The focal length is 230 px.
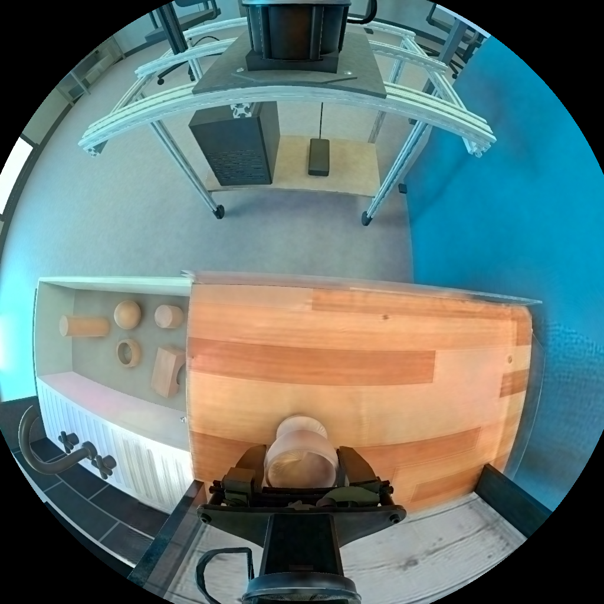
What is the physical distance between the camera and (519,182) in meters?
0.218

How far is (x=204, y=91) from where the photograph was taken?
0.456 ft

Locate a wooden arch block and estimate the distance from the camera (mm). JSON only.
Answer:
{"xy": [162, 375], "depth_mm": 234}

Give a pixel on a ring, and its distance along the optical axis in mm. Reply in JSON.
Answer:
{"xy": [135, 346], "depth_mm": 260}

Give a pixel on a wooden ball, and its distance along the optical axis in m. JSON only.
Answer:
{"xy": [124, 312], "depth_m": 0.234}

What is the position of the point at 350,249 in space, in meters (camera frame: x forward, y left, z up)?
(0.745, -0.166, 0.180)

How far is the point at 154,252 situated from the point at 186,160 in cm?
46.0

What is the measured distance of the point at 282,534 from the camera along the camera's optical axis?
0.054m

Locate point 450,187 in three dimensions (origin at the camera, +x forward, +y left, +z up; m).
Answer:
(0.459, -0.397, 0.305)

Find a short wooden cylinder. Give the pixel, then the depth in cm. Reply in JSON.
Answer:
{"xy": [167, 312], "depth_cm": 24.3}

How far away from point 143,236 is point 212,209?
0.369 meters

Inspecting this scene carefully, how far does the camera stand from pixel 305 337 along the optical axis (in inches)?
7.06

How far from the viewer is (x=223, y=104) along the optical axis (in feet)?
0.523

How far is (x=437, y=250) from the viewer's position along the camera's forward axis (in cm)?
57.6

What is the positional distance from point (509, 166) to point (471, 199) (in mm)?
141

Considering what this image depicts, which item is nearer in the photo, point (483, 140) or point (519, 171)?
point (483, 140)

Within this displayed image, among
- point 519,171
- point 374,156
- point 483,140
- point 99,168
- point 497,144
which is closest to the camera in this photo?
point 483,140

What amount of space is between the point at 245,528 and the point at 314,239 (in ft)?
2.484

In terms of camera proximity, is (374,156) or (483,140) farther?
(374,156)

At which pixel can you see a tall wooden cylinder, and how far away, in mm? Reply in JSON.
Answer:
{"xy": [92, 328], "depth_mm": 228}

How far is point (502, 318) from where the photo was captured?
0.181 metres

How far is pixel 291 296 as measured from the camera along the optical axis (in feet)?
0.600
